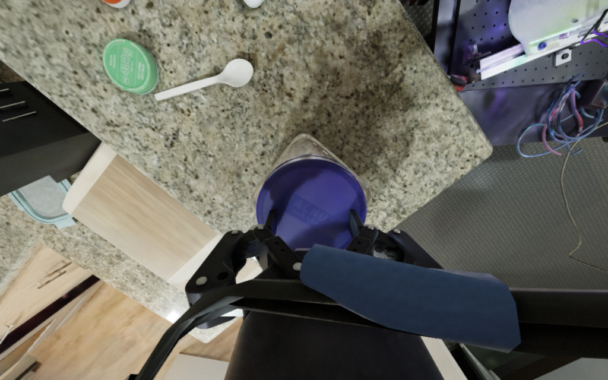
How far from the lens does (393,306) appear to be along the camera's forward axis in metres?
0.024

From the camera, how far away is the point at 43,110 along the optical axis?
1.164 ft

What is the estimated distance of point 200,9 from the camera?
0.282 metres

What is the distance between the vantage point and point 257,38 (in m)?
0.294

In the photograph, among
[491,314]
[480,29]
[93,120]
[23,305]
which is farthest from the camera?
[23,305]

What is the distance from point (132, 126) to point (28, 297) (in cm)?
123.2

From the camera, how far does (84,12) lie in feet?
0.930

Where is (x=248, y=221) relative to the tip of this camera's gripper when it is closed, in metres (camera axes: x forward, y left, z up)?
(0.186, 0.122, -0.038)

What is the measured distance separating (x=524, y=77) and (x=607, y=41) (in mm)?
195

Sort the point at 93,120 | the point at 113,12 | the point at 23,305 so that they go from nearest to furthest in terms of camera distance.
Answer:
1. the point at 113,12
2. the point at 93,120
3. the point at 23,305

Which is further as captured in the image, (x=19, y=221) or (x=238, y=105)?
(x=19, y=221)

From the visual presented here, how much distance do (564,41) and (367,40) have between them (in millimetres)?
510

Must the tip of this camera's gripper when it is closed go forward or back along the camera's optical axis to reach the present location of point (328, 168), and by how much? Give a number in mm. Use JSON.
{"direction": "back", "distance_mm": 24}

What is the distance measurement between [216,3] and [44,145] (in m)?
0.383

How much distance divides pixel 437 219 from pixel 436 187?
53.52 inches

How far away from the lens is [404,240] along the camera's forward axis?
0.135 metres

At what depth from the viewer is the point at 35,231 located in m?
0.522

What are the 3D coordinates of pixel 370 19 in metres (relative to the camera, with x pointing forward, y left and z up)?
(0.286, -0.098, 0.253)

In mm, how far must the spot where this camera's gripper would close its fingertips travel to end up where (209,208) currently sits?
265

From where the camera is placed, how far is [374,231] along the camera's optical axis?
0.480 ft

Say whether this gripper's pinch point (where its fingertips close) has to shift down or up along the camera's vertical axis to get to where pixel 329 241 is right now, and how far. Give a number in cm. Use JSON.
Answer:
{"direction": "down", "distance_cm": 2.9}

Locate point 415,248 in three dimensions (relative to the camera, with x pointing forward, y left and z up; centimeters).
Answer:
(12.6, -7.3, -3.8)

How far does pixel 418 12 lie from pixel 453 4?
0.853 metres

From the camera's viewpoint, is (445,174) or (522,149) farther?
(522,149)

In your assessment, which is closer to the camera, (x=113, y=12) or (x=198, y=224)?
(x=113, y=12)

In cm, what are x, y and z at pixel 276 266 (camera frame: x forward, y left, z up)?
(11.5, 1.6, -4.5)

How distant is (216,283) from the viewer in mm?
99
